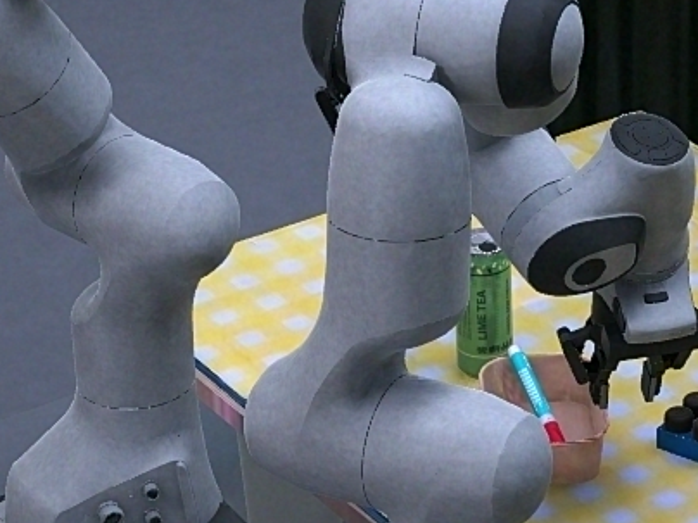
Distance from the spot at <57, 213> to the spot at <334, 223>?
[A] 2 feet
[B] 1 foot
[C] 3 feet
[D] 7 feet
A
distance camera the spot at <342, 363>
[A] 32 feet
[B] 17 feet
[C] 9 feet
C
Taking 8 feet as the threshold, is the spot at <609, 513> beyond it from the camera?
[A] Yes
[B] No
A
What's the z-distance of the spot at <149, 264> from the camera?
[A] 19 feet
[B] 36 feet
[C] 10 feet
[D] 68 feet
C
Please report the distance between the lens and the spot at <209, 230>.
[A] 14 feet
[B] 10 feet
B
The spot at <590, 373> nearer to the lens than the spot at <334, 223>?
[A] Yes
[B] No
B
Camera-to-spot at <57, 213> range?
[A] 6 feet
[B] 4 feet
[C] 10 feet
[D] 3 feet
C
